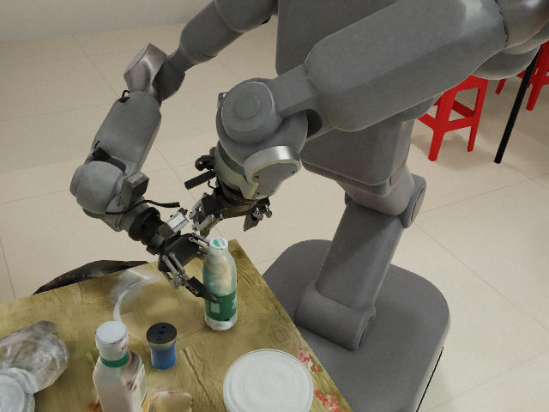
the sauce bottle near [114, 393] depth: 0.736 m
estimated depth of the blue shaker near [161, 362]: 0.877 m
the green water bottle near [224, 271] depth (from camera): 0.885 m
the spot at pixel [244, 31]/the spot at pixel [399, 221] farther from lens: the spot at pixel [399, 221]
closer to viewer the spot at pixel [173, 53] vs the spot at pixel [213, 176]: the spot at pixel [213, 176]
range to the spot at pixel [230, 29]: 1.045 m
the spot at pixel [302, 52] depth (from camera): 0.938 m
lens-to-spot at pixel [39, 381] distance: 0.826 m
